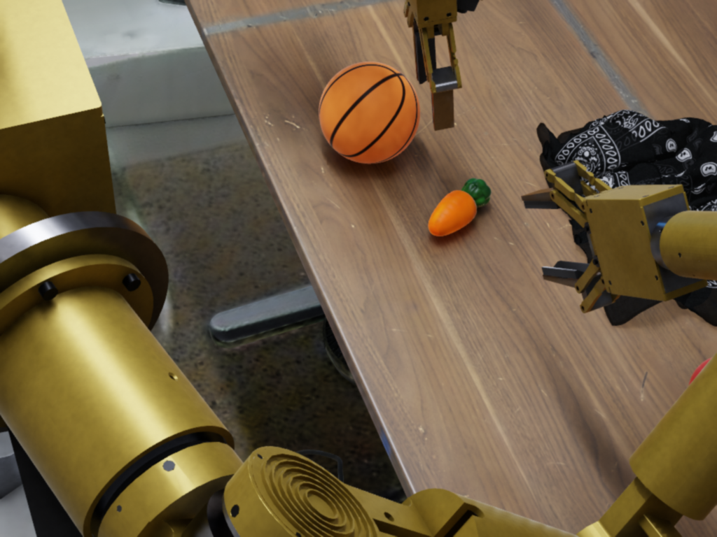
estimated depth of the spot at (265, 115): 5.3 feet
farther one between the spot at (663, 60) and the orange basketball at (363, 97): the spot at (663, 60)
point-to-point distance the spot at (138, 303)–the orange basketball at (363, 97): 2.2 feet
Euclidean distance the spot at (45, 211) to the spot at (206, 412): 0.7 feet
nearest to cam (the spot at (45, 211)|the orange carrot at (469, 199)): the spot at (45, 211)
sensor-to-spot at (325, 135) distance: 5.0 feet
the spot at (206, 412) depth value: 2.5 feet
